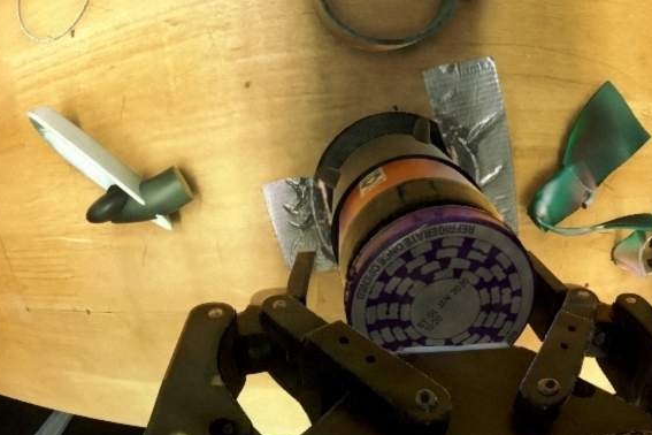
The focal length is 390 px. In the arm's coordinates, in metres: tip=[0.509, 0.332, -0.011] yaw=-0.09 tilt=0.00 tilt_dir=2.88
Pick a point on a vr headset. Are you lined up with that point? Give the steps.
Vr headset: at (620, 136)
Where the gripper would land: (392, 205)
Error right in the picture ≈ 0.168 m
Error up in the picture ≈ 0.056 m
Picture right, in the arm's axes = (cos(yaw), sin(yaw)) = (cos(-0.09), sin(-0.09)) = (0.996, -0.090)
Picture up, in the arm's axes = (-sin(yaw), cos(yaw)) = (0.090, 0.996)
Move = error right * picture right + error up * picture up = 0.168 * (0.996, -0.090) + 0.056 * (0.090, 0.996) = (0.172, 0.041) m
Goal = tip + move = (0.509, 0.332) + (0.172, 0.041) = (0.681, 0.373) m
Distance to move = sqrt(0.172^2 + 0.041^2) = 0.177 m
Lined up (within 0.02 m)? 0.177 >= 0.02, so no
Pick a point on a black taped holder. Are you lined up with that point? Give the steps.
Black taped holder: at (466, 131)
Where the gripper would land: (392, 205)
Error right in the picture ≈ 0.047 m
Error up in the picture ≈ 0.048 m
Picture right, in the arm's axes = (cos(yaw), sin(yaw)) = (cos(-0.09), sin(-0.09)) = (0.996, -0.090)
Picture up, in the arm's axes = (-sin(yaw), cos(yaw)) = (0.090, 0.996)
Move = error right * picture right + error up * picture up = 0.047 * (0.996, -0.090) + 0.048 * (0.090, 0.996) = (0.051, 0.044) m
Goal = tip + move = (0.509, 0.332) + (0.051, 0.044) = (0.560, 0.376) m
Distance to move = sqrt(0.051^2 + 0.044^2) = 0.067 m
Lined up (within 0.02 m)? 0.067 >= 0.02, so no
